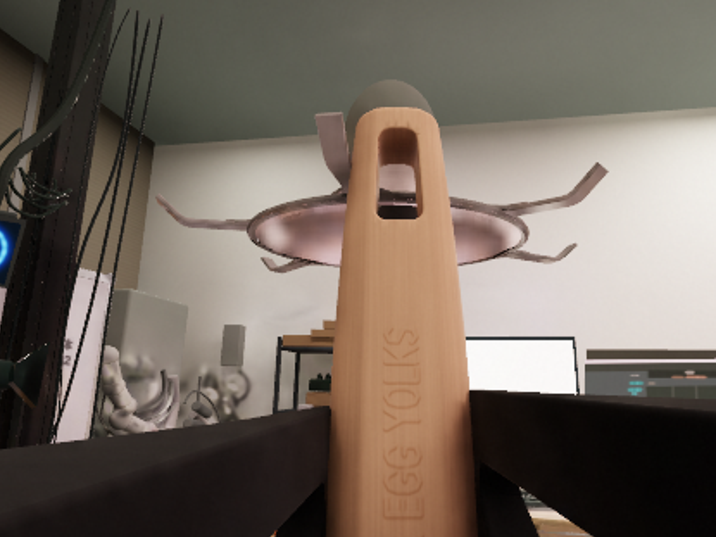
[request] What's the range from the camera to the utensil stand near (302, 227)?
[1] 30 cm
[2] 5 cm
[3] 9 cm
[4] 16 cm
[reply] 4
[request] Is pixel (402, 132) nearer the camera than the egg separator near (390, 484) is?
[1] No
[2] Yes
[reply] 1
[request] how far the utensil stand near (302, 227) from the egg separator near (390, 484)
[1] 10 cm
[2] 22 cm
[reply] 1
